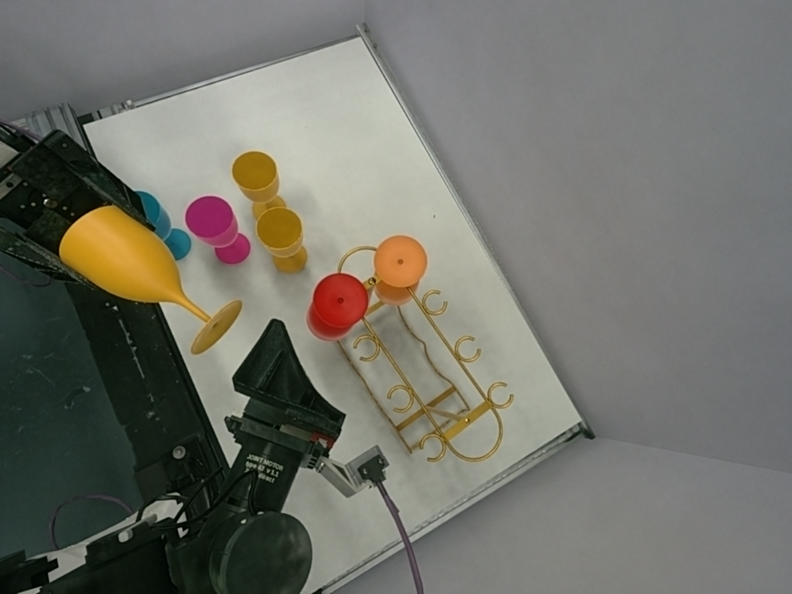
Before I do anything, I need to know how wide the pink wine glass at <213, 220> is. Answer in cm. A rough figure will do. 8
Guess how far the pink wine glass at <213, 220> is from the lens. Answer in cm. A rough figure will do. 80
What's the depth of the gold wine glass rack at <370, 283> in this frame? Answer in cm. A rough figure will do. 56
